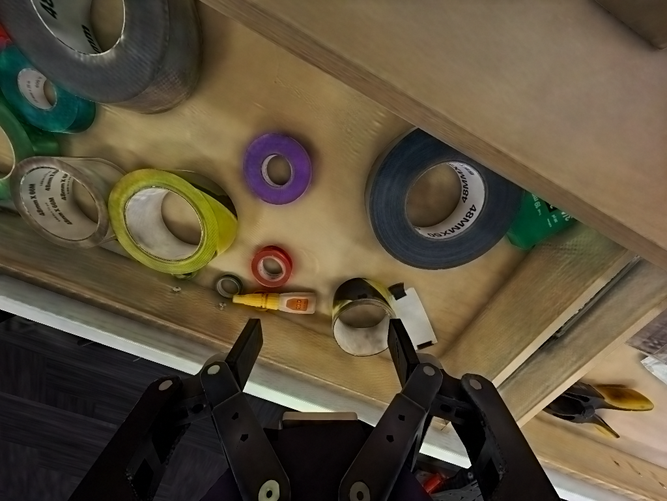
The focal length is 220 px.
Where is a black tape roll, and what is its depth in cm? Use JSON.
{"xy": [459, 244], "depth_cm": 24.1}
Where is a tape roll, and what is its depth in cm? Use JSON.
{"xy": [34, 188], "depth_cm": 23.6}
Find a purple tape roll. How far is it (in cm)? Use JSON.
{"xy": [258, 183], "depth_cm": 24.9}
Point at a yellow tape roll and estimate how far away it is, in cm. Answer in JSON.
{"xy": [129, 215], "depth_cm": 23.8}
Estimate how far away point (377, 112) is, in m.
0.240
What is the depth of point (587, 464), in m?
0.355
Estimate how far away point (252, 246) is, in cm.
29.6
